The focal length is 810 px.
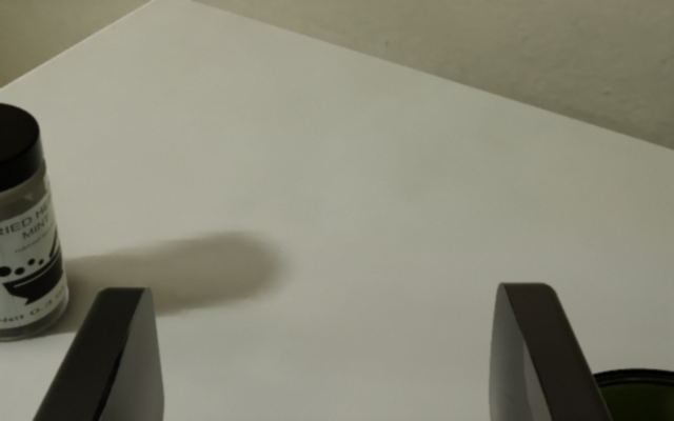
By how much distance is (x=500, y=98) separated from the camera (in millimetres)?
507

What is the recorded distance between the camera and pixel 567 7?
0.575 meters

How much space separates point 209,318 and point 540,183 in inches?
7.86

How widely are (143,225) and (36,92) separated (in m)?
0.137

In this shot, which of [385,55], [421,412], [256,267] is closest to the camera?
[421,412]

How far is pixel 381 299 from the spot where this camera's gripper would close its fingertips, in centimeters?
25.7

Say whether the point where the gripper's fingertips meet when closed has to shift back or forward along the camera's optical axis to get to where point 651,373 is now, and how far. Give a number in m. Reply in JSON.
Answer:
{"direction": "forward", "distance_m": 0.096}

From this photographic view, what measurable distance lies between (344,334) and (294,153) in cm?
13.2

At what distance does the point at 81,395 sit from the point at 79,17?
899 mm

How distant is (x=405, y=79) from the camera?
0.515 meters

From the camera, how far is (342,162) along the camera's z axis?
1.445 feet

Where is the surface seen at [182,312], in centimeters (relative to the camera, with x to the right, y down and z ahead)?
(-6.6, 4.4, 34.8)

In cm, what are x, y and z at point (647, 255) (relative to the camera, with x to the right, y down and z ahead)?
(15.4, 2.2, 40.1)

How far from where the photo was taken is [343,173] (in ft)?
1.421

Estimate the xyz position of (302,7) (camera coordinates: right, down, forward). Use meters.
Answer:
(-0.030, -0.179, 0.714)

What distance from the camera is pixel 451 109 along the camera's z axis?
491 mm

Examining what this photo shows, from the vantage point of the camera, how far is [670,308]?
372 millimetres

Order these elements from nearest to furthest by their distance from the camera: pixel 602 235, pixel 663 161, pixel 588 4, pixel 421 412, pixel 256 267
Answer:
1. pixel 421 412
2. pixel 256 267
3. pixel 602 235
4. pixel 663 161
5. pixel 588 4

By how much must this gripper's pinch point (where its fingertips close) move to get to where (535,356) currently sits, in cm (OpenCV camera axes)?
(2.2, -0.2, -2.2)

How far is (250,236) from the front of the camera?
0.388 m

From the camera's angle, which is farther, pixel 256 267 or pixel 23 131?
pixel 256 267

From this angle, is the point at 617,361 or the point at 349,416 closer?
the point at 349,416

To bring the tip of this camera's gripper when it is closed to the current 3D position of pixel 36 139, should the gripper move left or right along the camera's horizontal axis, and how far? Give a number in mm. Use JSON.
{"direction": "left", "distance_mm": 107}

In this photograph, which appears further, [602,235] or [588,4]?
[588,4]

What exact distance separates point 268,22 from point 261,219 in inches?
15.44

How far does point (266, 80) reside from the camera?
49.9cm

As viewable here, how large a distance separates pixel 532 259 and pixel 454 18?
29.6 centimetres
